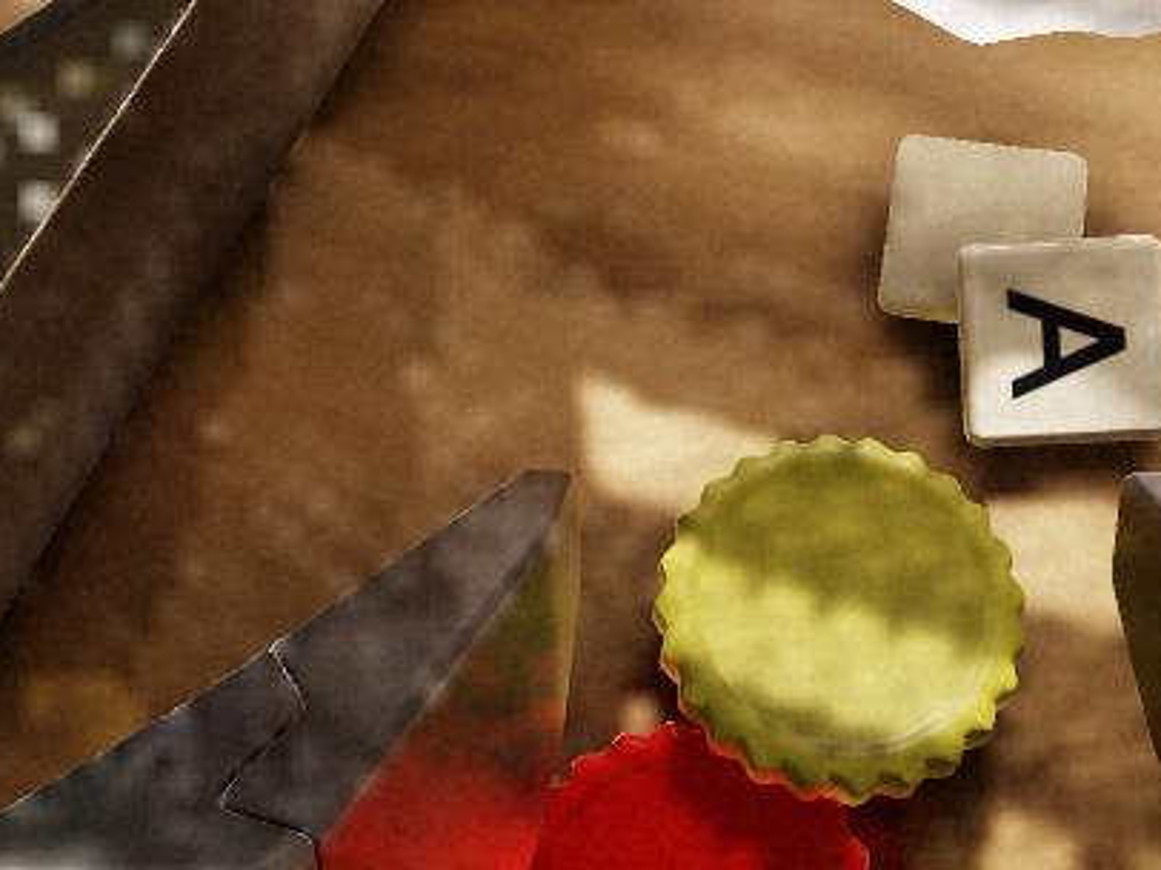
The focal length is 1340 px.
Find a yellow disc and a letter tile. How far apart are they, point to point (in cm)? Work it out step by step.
Yellow disc: pixel (804, 611), depth ≈ 11.3 cm
Letter tile: pixel (1088, 327), depth ≈ 12.2 cm
Gap in the image plane ≈ 3.5 cm
Depth gap = 12.2 - 11.3 = 0.9 cm
Distance = sqrt(gap in the image plane^2 + depth gap^2) = sqrt(3.5^2 + 0.9^2) = 3.6 cm
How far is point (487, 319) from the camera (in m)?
0.136
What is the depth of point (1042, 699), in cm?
11.8
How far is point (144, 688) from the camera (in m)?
0.124
